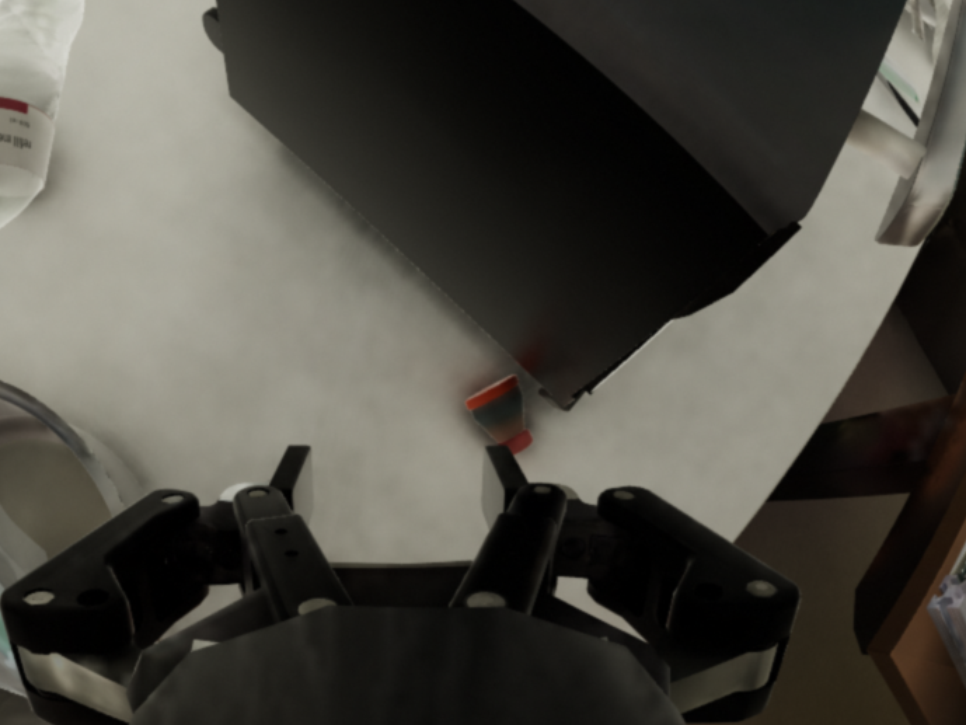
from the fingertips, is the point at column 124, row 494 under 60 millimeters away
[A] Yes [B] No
[B]
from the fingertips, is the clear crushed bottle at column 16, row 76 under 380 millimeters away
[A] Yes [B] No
[A]
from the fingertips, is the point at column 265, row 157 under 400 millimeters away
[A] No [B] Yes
[B]
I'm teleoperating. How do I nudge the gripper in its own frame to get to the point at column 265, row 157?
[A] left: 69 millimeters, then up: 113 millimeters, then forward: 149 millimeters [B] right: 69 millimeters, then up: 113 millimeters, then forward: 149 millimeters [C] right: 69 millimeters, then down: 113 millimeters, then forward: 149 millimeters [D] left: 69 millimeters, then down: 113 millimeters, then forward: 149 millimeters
[A]
